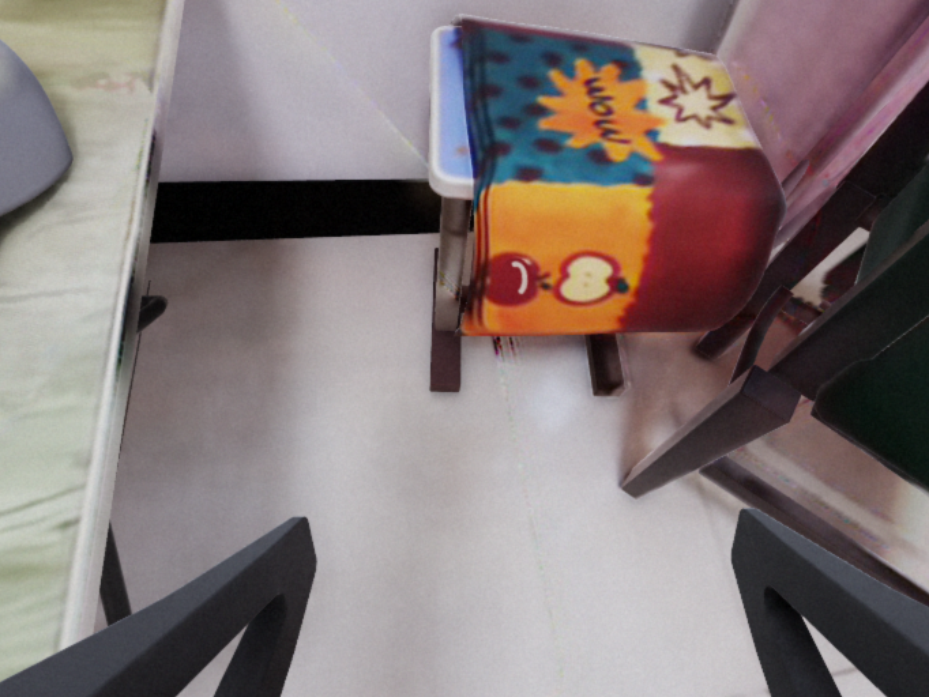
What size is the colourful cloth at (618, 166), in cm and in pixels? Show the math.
True size ≈ 34.4 cm
Edge pixels: (617, 37), (621, 333)
Size in pixels = √((621 - 617)² + (333 - 37)²) = 296 px
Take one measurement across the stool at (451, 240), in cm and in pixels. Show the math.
True size ≈ 47.9 cm
Edge pixels: (451, 26), (451, 391)
Size in pixels = 391 - 26 = 365 px
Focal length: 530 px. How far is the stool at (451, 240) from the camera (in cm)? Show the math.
Depth = focal length × true size / size in pixels = 530 × 47.9 / 365 = 69.6 cm
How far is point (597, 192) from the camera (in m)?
0.485
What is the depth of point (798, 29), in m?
0.628
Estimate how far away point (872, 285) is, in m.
0.373
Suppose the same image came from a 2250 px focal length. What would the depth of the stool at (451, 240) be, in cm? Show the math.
Depth = focal length × true size / size in pixels = 2250 × 47.9 / 365 = 295.3 cm
